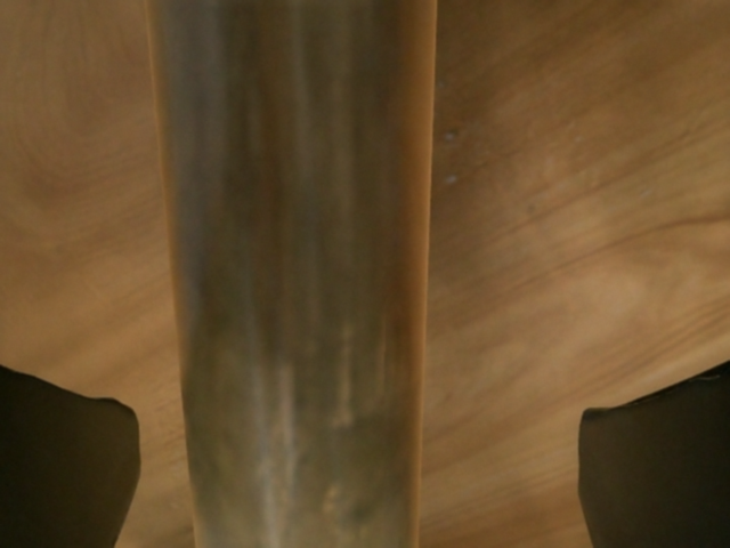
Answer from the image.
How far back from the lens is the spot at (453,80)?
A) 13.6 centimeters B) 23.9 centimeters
A
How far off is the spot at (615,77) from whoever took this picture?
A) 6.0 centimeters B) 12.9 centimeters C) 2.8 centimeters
B
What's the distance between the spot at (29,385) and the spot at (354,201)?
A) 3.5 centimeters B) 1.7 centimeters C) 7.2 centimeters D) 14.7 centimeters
A
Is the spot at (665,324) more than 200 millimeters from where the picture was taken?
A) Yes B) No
B
